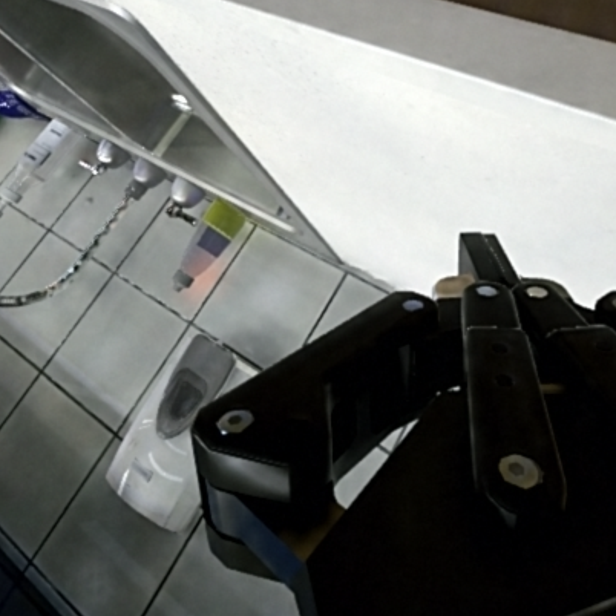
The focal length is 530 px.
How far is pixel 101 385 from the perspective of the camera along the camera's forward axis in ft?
3.262

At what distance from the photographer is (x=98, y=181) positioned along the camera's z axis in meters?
1.132

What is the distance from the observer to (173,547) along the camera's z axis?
0.878 meters

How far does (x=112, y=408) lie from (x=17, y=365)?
0.225 metres

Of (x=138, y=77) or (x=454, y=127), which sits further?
(x=138, y=77)

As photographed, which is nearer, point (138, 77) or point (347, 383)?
point (347, 383)

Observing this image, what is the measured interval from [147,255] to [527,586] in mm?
1031

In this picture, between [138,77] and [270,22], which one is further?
[138,77]

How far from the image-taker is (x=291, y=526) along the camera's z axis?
0.283 ft

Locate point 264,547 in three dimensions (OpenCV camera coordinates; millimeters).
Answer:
(-5, 34, 90)

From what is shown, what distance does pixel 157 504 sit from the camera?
0.817 meters

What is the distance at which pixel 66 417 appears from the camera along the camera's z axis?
100.1cm

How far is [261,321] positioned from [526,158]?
0.708m

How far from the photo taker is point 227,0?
0.268 meters

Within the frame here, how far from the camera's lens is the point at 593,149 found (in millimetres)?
204

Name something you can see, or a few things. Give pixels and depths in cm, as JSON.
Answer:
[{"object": "clear pump bottle", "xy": [29, 172], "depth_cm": 106.4}, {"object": "dispenser", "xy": [192, 385], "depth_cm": 81.0}, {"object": "faucet spout", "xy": [97, 241], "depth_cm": 97.8}]

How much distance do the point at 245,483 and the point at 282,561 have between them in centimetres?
1.2

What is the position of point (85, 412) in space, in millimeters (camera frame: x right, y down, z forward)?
(-356, 155, 991)
